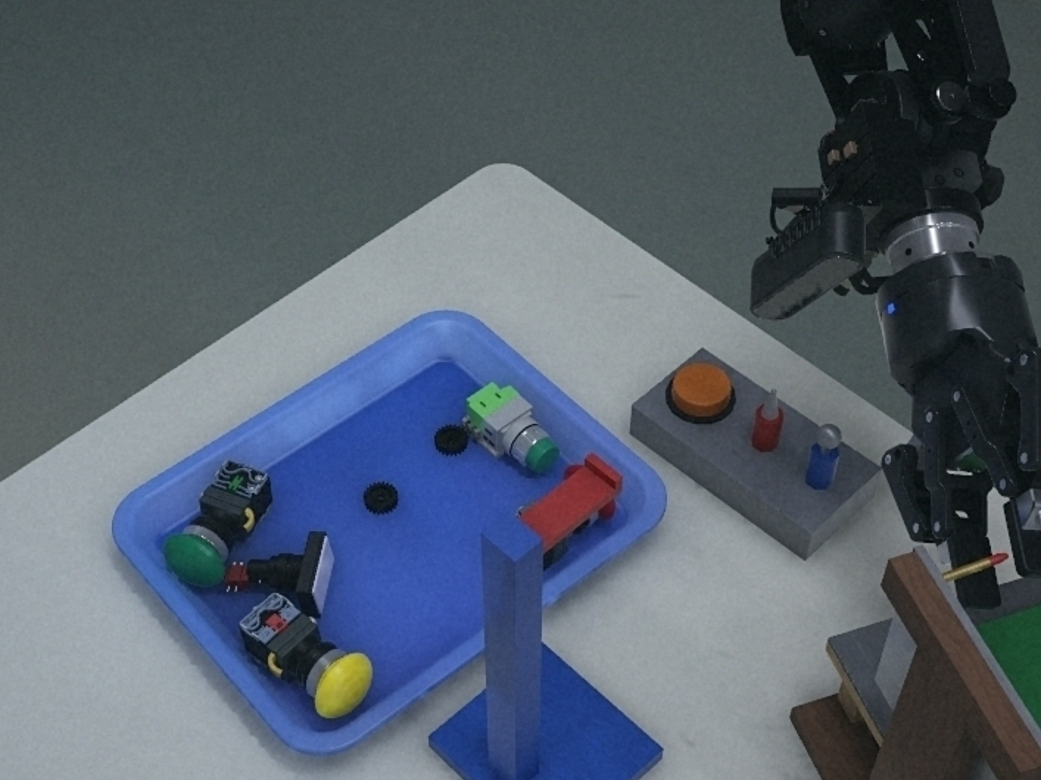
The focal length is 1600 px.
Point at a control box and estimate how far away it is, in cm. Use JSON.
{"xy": [719, 430], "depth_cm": 100.6}
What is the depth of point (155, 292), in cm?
216.0
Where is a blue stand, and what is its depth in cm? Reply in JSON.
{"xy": [557, 754], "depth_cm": 88.8}
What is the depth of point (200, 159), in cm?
232.7
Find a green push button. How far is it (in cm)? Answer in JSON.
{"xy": [196, 555], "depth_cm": 95.1}
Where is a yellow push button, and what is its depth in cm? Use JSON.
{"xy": [349, 682], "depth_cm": 89.5}
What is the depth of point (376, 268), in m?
1.15
